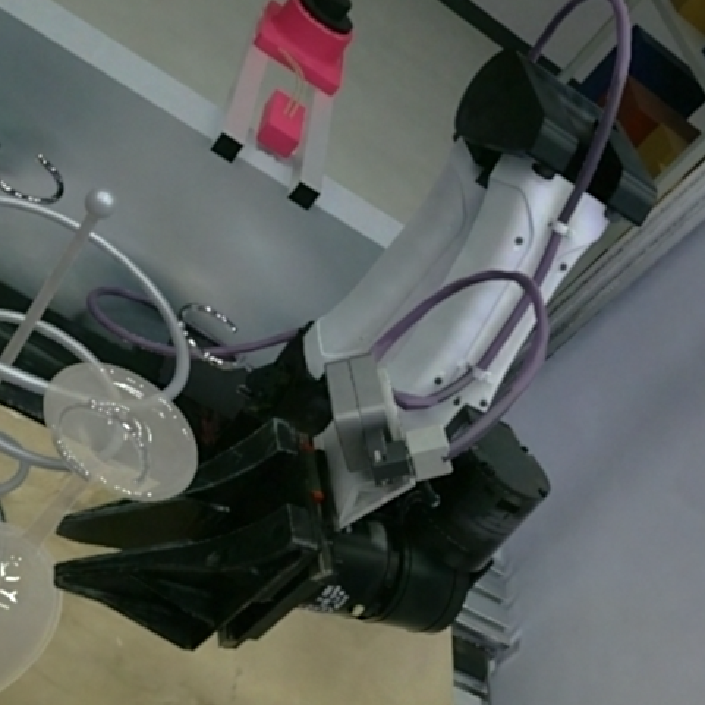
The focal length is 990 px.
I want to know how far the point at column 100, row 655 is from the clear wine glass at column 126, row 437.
28.5 centimetres.
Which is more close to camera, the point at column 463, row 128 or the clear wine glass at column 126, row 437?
The clear wine glass at column 126, row 437.
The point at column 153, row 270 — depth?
92.9 centimetres.
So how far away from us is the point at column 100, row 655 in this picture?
65.1 centimetres.
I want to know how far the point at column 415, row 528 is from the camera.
51.8 centimetres.
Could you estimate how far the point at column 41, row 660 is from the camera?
62.5 centimetres.
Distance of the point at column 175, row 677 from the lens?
67.4 centimetres.
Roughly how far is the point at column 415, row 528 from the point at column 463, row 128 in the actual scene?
26.1 centimetres.
